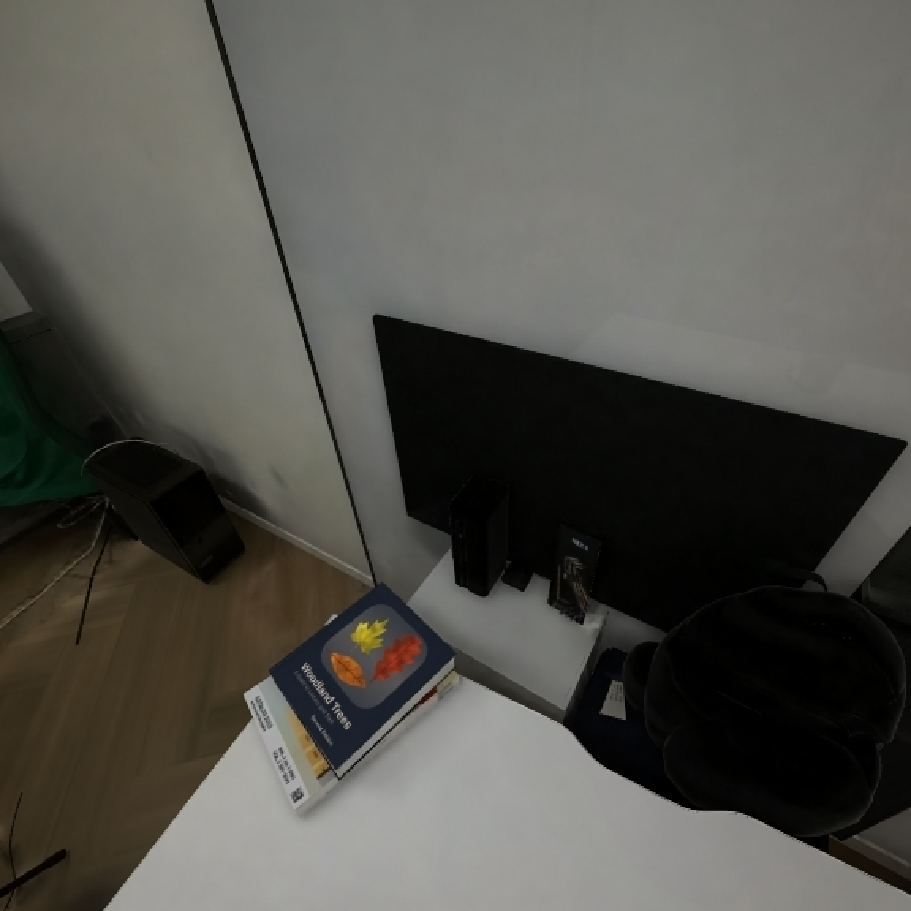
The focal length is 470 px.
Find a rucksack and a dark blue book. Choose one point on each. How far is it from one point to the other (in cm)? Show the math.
Rucksack: pixel (829, 671), depth ≈ 66.0 cm
Dark blue book: pixel (339, 714), depth ≈ 71.7 cm
Offset in the image plane ≈ 70.4 cm
Depth offset = 71.7 − 66.0 = 5.7 cm
Distance = √(offset in the image plane² + depth offset²) = √(70.4² + 5.7²) = 70.6 cm
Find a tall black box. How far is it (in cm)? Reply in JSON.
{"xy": [483, 543], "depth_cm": 100.5}
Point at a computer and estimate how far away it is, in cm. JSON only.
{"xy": [189, 503], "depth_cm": 165.1}
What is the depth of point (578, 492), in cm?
94.6
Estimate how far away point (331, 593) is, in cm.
181.2
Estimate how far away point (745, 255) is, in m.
0.575
